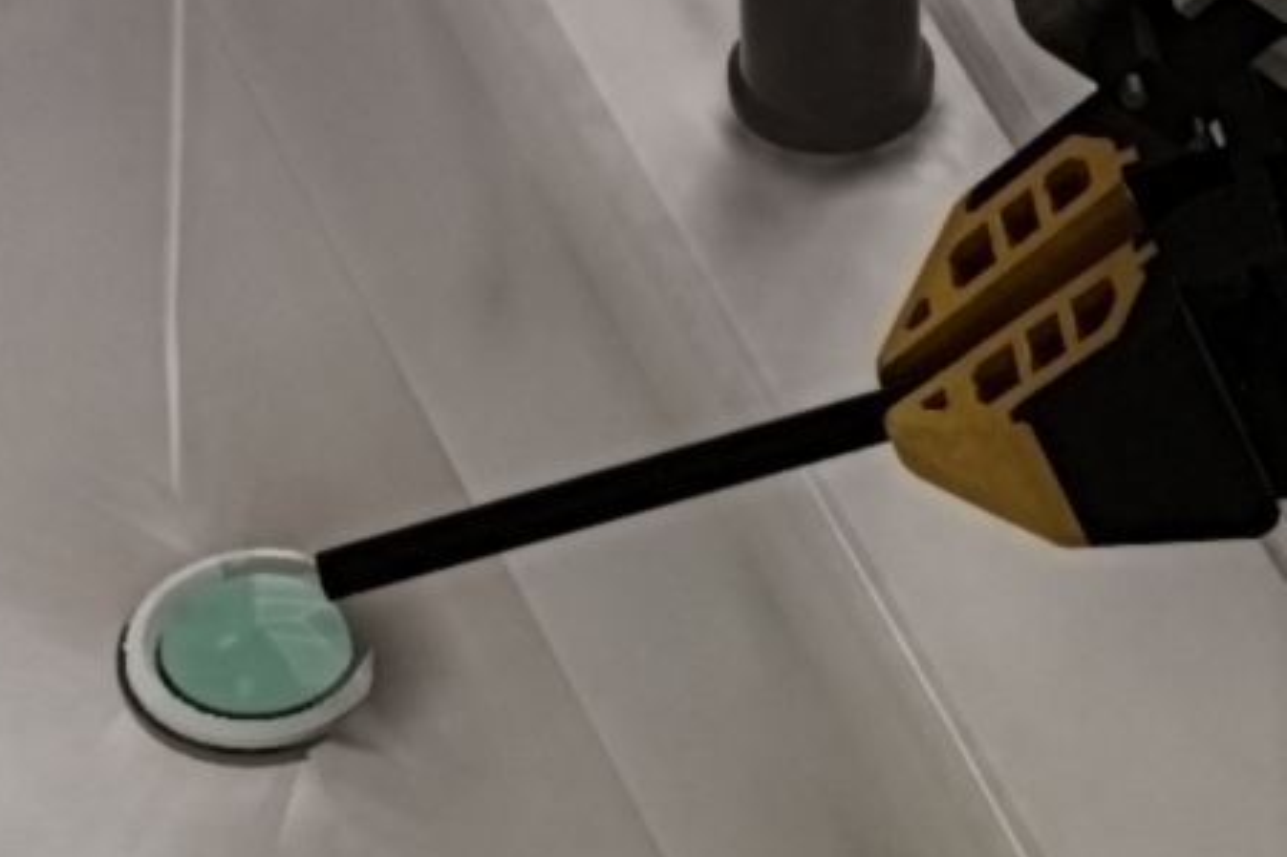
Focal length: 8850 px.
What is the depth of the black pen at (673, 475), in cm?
164.3
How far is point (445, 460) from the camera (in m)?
2.01
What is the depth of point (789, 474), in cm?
185.8
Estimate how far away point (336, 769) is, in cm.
197.4
